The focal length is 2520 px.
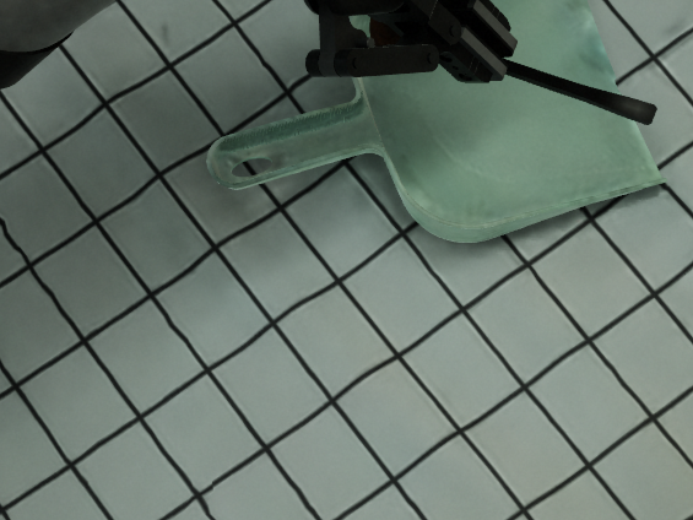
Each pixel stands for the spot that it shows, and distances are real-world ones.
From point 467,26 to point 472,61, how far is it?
0.72 inches

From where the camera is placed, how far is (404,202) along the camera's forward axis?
117.5cm

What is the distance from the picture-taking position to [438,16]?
3.608 feet

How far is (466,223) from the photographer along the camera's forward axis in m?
1.15

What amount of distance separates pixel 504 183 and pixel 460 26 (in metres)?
0.10

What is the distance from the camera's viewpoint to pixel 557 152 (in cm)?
118.8

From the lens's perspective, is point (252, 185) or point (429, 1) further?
point (252, 185)

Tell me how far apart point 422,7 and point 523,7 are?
5.61 inches

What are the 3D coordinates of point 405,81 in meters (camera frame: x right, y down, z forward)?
(0.028, -0.086, 1.208)

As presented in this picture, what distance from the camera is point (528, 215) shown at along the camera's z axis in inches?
45.46

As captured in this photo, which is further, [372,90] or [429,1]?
[372,90]

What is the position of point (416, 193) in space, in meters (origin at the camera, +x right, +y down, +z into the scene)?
(0.033, -0.032, 1.187)

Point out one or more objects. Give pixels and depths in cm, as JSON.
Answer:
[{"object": "spoon", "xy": [569, 88], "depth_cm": 114.1}]

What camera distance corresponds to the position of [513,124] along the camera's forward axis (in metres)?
1.20

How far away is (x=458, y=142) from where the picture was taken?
3.918 ft

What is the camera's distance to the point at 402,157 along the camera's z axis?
1195 millimetres

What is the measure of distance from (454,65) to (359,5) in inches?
3.04

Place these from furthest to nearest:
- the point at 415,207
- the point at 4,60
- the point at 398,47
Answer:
the point at 415,207, the point at 398,47, the point at 4,60
